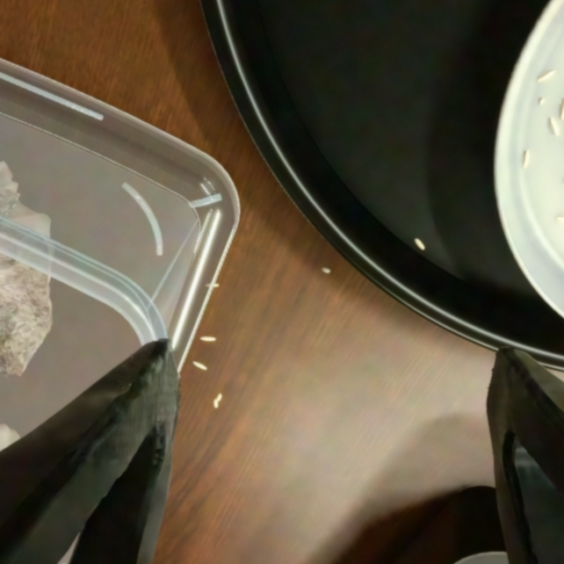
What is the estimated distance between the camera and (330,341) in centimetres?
28.0

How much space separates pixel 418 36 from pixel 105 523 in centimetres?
18.6

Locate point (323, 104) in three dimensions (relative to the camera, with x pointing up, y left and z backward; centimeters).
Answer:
(6.9, -1.6, -22.1)

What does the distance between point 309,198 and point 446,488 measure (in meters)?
0.189

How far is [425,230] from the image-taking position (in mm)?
240

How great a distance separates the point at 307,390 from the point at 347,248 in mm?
98

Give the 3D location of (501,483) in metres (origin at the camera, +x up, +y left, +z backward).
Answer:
(-0.031, -0.034, -0.090)

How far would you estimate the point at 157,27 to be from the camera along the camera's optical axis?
8.65 inches

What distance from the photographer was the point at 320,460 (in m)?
0.320

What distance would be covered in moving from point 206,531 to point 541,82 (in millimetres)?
306

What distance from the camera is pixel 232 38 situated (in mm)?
196

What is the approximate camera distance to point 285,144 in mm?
214

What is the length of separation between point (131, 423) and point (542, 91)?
0.191 m

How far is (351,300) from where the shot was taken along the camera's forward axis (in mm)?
267

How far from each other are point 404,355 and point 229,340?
85 millimetres

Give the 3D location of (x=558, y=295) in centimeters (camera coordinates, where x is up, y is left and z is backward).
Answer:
(-0.5, -10.9, -22.7)

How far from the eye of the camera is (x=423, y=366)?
280 millimetres

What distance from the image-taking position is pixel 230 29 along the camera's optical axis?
19.4 cm
